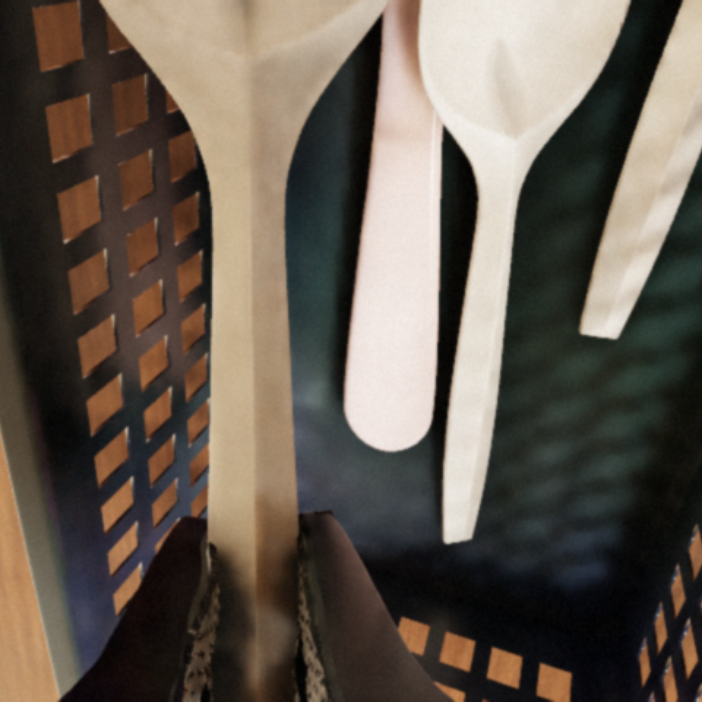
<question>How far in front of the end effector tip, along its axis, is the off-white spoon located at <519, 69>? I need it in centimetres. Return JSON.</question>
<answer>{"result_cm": 7}</answer>
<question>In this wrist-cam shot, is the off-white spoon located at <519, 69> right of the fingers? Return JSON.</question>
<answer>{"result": true}</answer>
